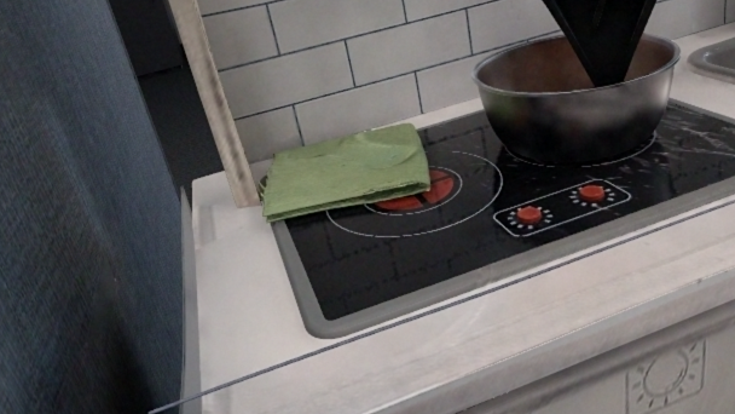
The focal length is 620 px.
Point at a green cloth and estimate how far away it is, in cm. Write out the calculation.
Location: (347, 179)
Edges: (263, 190), (425, 155)
Span in the image = sqrt((425 - 263)^2 + (190 - 155)^2) = 166 px
Actual span ≈ 10.4 cm
Depth = focal length * actual span / span in the image = 620 * 10.4 / 166 = 38.8 cm
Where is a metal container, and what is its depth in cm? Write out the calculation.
Location: (544, 102)
Edges: (481, 99), (669, 96)
Span in the image = sqrt((669 - 481)^2 + (99 - 96)^2) = 188 px
Actual span ≈ 10.4 cm
Depth = focal length * actual span / span in the image = 620 * 10.4 / 188 = 34.3 cm
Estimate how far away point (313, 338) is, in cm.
26.7
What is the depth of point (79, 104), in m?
0.558
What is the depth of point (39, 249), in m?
0.354
